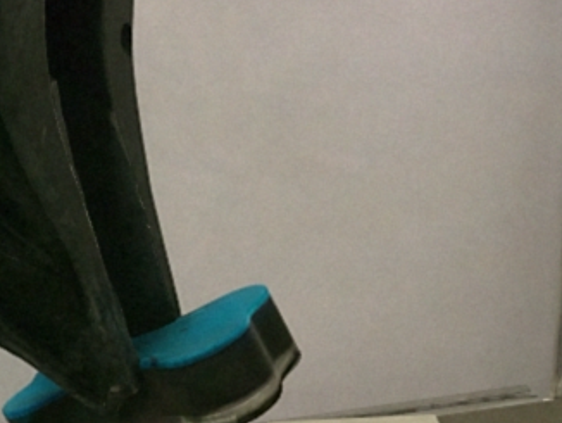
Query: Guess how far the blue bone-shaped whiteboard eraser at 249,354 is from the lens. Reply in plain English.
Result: Approximately 19.7 centimetres.
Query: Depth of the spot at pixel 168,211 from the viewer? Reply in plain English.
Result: Estimated at 72.2 centimetres.
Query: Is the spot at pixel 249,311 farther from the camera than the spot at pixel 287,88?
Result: no
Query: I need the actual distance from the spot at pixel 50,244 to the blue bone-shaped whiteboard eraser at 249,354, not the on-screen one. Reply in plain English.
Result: The distance is about 5.0 centimetres.
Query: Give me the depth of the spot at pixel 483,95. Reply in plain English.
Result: The camera is 74.9 centimetres from the spot at pixel 483,95.
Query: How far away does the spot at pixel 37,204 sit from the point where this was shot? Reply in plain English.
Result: 19.4 centimetres.
